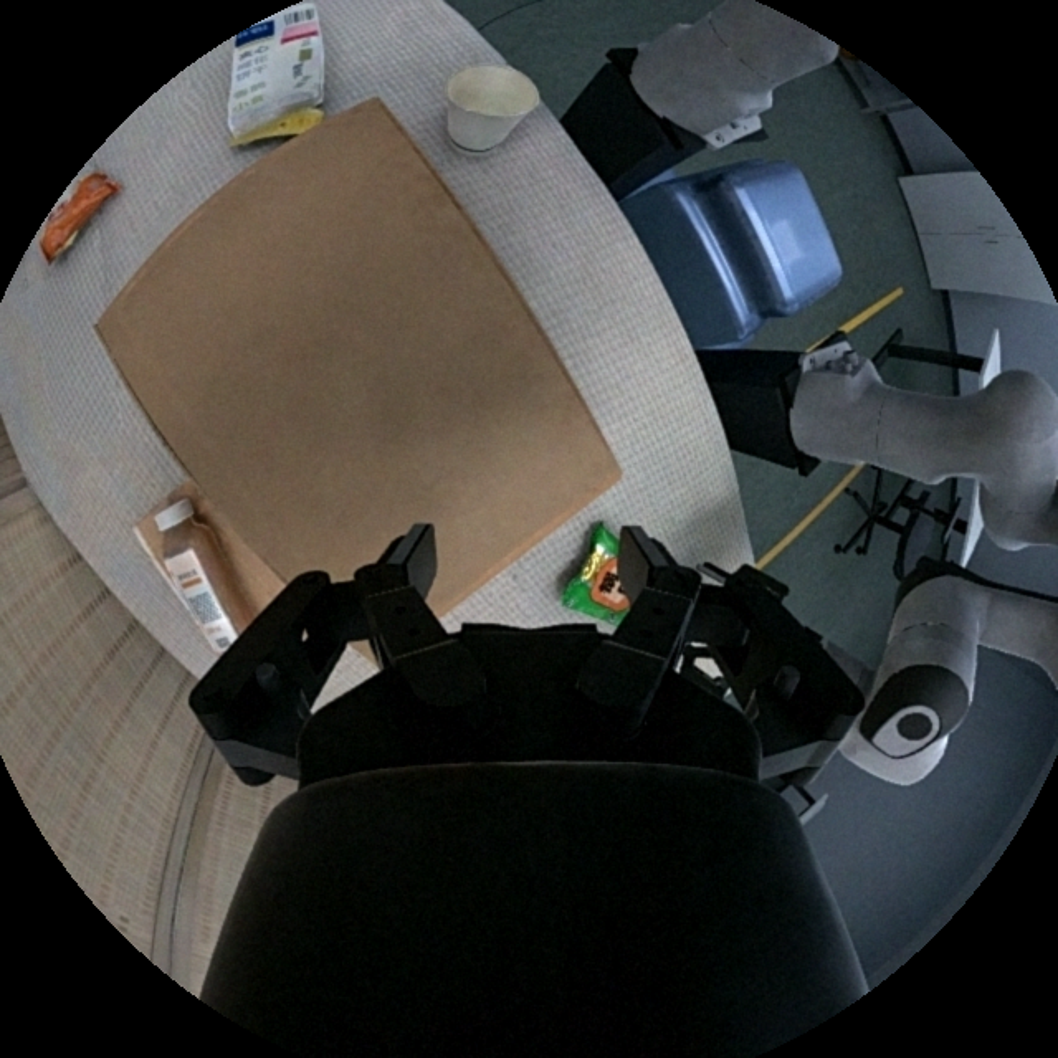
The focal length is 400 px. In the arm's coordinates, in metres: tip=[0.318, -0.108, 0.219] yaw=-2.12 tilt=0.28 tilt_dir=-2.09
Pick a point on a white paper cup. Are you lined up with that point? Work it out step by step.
White paper cup: at (476, 129)
Where the gripper would land: (475, 473)
Offset right in the image: about 0.006 m
Offset up in the image: about 0.296 m
Image right, in the arm's axes = (cos(yaw), sin(yaw)) = (cos(-2.12), sin(-2.12)) = (-0.522, -0.853)
Image up, in the arm's axes = (-sin(yaw), cos(yaw)) = (0.853, -0.522)
Move = offset right * image right + offset up * image up = 0.006 * (-0.522, -0.853) + 0.296 * (0.853, -0.522) = (0.249, -0.160) m
Goal = tip + move = (0.318, -0.108) + (0.249, -0.160) = (0.567, -0.268) m
Distance to move = sqrt(0.249^2 + (-0.160)^2) = 0.296 m
Lined up (within 0.02 m)? 0.296 >= 0.02, so no
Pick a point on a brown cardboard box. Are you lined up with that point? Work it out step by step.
Brown cardboard box: at (392, 354)
Where the gripper would land: (475, 473)
Offset right in the image: about -0.051 m
Offset up in the image: about 0.081 m
Image right, in the arm's axes = (cos(yaw), sin(yaw)) = (cos(-2.12), sin(-2.12)) = (-0.522, -0.853)
Image up, in the arm's axes = (-sin(yaw), cos(yaw)) = (0.853, -0.522)
Move = offset right * image right + offset up * image up = -0.051 * (-0.522, -0.853) + 0.081 * (0.853, -0.522) = (0.096, 0.001) m
Goal = tip + move = (0.318, -0.108) + (0.096, 0.001) = (0.414, -0.107) m
Distance to move = sqrt(0.096^2 + 0.001^2) = 0.096 m
Lined up (within 0.02 m)? 0.096 >= 0.02, so no
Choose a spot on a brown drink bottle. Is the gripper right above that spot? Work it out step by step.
Brown drink bottle: at (187, 567)
Where the gripper would land: (475, 473)
Offset right in the image: about -0.276 m
Offset up in the image: about -0.076 m
Image right, in the arm's axes = (cos(yaw), sin(yaw)) = (cos(-2.12), sin(-2.12)) = (-0.522, -0.853)
Image up, in the arm's axes = (-sin(yaw), cos(yaw)) = (0.853, -0.522)
Move = offset right * image right + offset up * image up = -0.276 * (-0.522, -0.853) + (-0.076) * (0.853, -0.522) = (0.079, 0.275) m
Goal = tip + move = (0.318, -0.108) + (0.079, 0.275) = (0.397, 0.167) m
Distance to move = sqrt(0.079^2 + 0.275^2) = 0.286 m
Lined up (within 0.02 m)? 0.286 >= 0.02, so no
